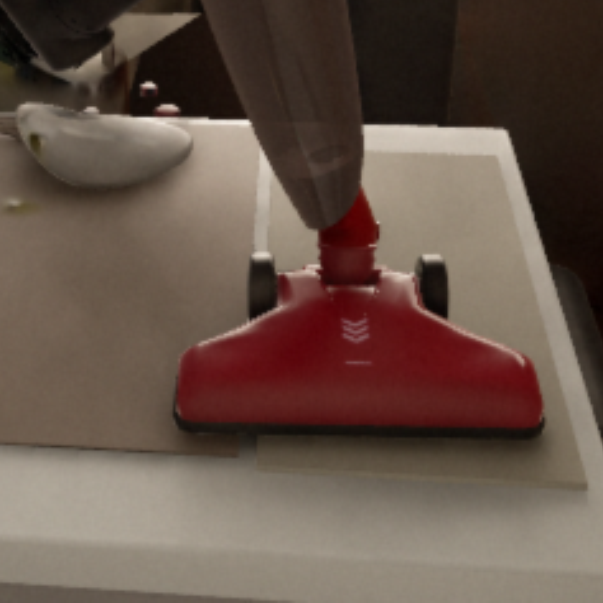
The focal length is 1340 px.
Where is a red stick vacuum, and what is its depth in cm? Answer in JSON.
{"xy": [301, 370], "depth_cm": 84.2}
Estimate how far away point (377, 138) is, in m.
1.237
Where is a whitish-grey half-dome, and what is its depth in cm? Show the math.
Position in the image: (82, 141)
Edge pixels: (23, 139), (180, 162)
Apparent size = √((180 − 23)² + (162 − 139)²) = 159 px
True size ≈ 14.0 cm
Depth = focal length × true size / apparent size = 1340 × 14.0 / 159 = 118.0 cm
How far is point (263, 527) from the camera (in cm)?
77.9
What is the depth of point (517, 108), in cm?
230.0
